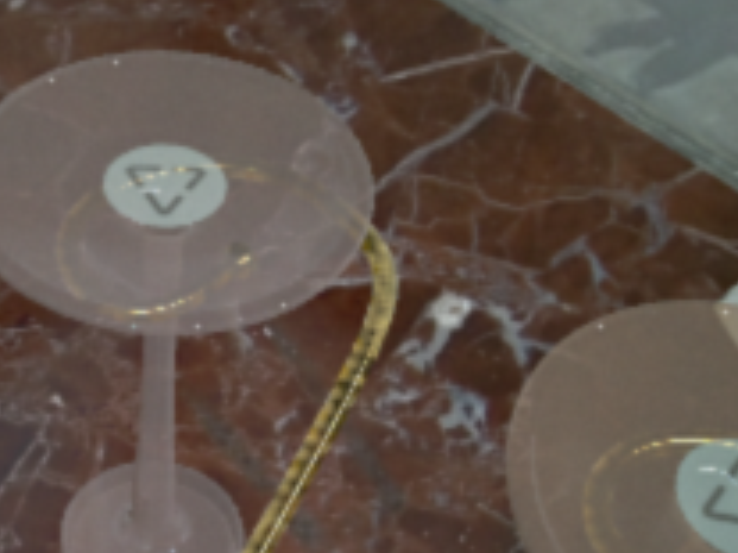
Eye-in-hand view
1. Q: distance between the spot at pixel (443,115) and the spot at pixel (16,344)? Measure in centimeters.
I'd say 26.2 cm.
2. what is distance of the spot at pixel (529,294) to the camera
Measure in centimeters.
69.9 cm from the camera.
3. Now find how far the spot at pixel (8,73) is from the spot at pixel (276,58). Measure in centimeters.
About 14.0 cm apart.
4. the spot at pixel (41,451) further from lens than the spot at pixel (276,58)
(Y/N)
N
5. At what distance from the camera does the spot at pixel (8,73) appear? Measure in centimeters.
It's roughly 73.9 cm from the lens.
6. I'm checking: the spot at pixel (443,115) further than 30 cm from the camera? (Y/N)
Y
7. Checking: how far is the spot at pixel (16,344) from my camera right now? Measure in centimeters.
That's 62.9 cm.
